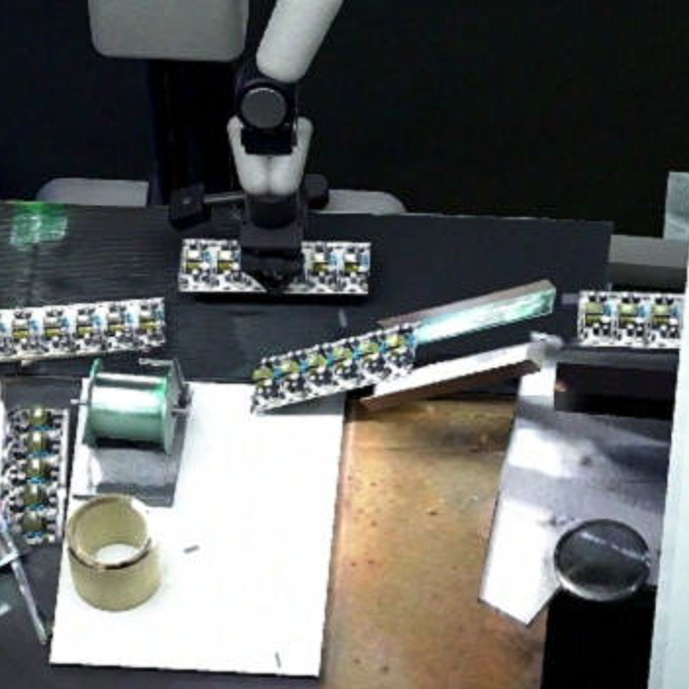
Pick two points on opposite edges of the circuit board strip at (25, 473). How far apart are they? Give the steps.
Physical size ≈ 6.9 cm
Edges: (0, 472), (66, 476)
Size in the image = √((66 - 0)² + (476 - 472)²) = 66 px
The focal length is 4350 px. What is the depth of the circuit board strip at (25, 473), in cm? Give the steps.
Depth = focal length · physical size / size in the image = 4350 · 6.9 / 66 = 454.8 cm
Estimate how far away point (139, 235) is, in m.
4.715
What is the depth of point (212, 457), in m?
4.532
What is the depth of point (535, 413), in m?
4.505
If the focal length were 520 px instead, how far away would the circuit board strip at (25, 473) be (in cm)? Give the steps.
Depth = focal length · physical size / size in the image = 520 · 6.9 / 66 = 54.4 cm
